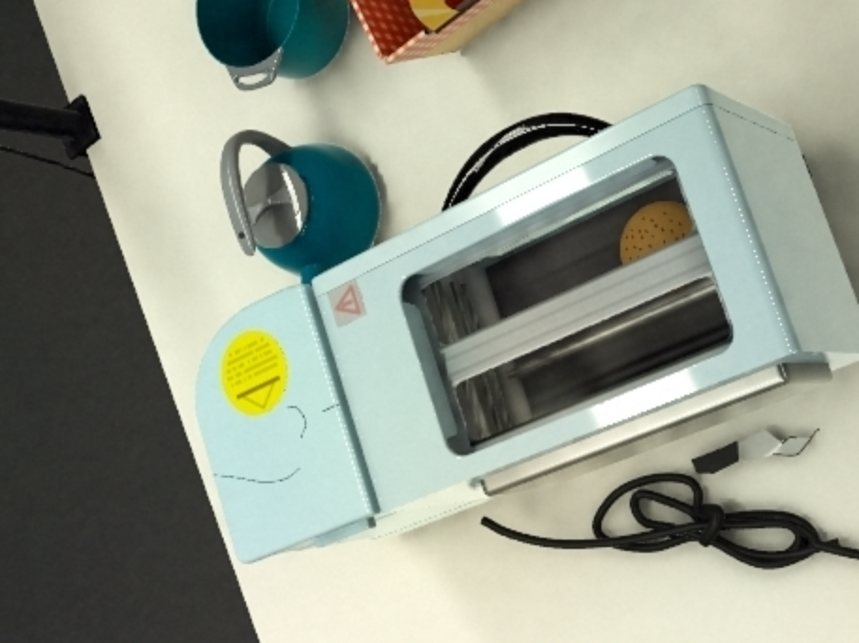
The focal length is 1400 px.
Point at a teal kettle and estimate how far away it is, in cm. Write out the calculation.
Pixel: (341, 239)
Edges: (286, 272), (308, 143)
Size in the image = sqrt((308 - 286)^2 + (272 - 143)^2) = 131 px
Physical size: about 11.1 cm
Distance = focal length * physical size / size in the image = 1400 * 11.1 / 131 = 118.6 cm
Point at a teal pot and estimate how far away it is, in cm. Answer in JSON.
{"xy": [303, 14], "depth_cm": 116.0}
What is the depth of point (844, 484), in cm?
101.2
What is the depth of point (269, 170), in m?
1.17
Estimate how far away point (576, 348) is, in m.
1.05
